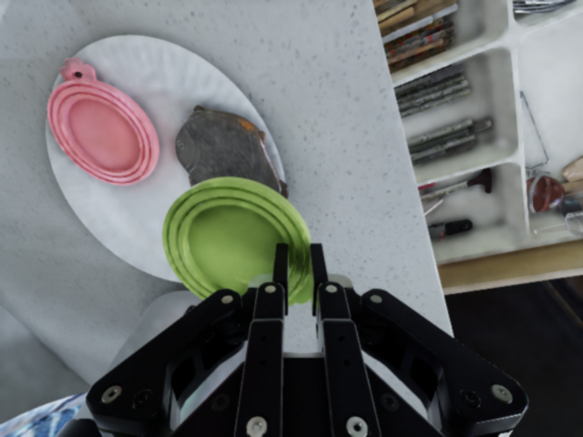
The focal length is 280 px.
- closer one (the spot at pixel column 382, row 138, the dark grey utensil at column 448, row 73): The spot at pixel column 382, row 138.
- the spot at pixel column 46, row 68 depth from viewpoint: 24 cm.
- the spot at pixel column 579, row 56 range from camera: 29 cm.
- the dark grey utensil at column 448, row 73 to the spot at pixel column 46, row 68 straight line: 38 cm.
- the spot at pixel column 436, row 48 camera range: 30 cm.
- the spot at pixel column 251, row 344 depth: 9 cm.
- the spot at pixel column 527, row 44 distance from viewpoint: 29 cm.
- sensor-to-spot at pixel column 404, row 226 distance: 24 cm.
